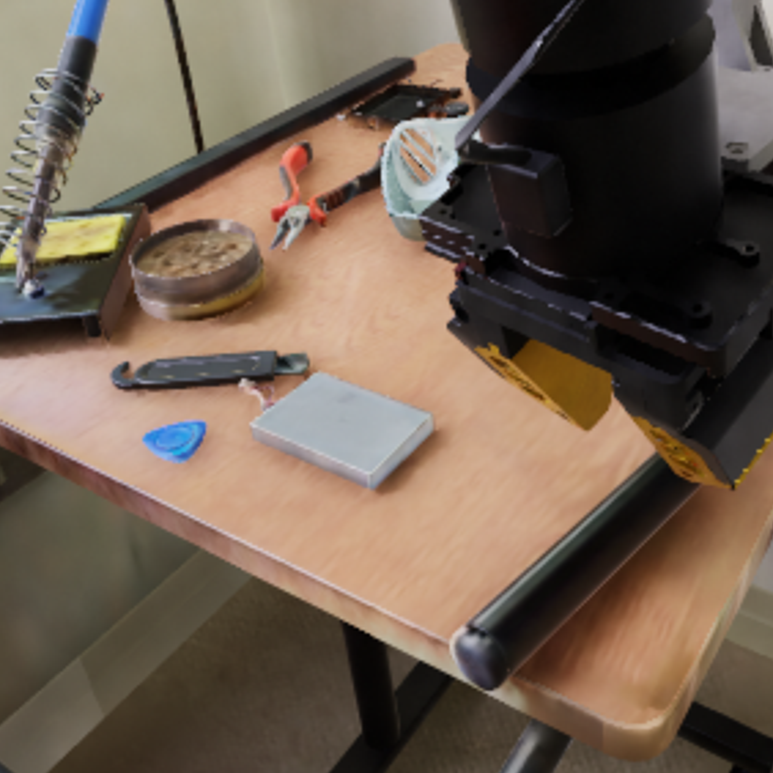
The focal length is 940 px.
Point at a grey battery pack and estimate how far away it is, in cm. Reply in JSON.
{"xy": [291, 426], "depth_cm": 36.4}
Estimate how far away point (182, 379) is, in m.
0.399
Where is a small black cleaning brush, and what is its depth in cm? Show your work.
Pixel: (220, 376)
Edge pixels: (110, 378), (309, 363)
Size in the image = sqrt((309 - 110)^2 + (378 - 363)^2) = 200 px
Actual size ≈ 8.6 cm
Depth = focal length * actual size / size in the image = 940 * 8.6 / 200 = 40.4 cm
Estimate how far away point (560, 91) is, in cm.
20.4
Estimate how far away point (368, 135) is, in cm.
63.3
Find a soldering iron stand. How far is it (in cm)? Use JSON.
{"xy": [50, 289], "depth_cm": 44.7}
